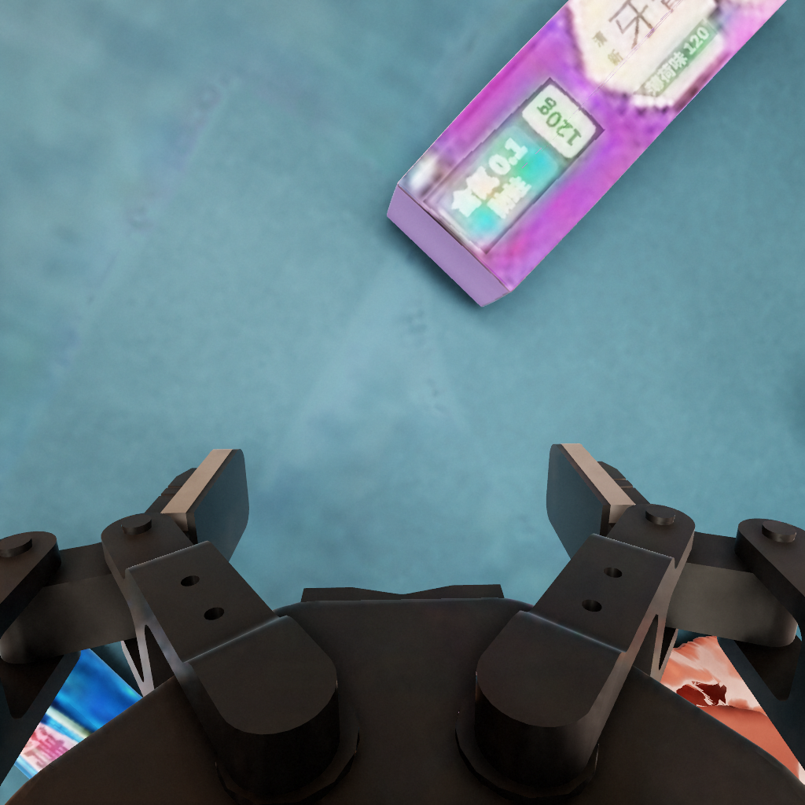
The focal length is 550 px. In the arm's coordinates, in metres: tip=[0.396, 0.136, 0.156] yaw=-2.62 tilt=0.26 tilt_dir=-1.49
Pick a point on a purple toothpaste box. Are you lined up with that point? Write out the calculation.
Purple toothpaste box: at (593, 86)
Where the gripper would land: (375, 437)
Offset right in the image ≈ 0.073 m
Offset up in the image ≈ 0.124 m
Image right, in the arm's axes = (cos(yaw), sin(yaw)) = (cos(-2.62), sin(-2.62)) = (-0.867, -0.498)
Image up, in the arm's axes = (-sin(yaw), cos(yaw)) = (0.498, -0.867)
Move = offset right × image right + offset up × image up = 0.073 × (-0.867, -0.498) + 0.124 × (0.498, -0.867) = (-0.002, -0.144) m
Goal = tip + move = (0.396, 0.136) + (-0.002, -0.144) = (0.394, -0.008) m
Length of the move = √((-0.002)² + (-0.144)²) = 0.144 m
Lined up (within 0.02 m)? 0.144 ≥ 0.02, so no
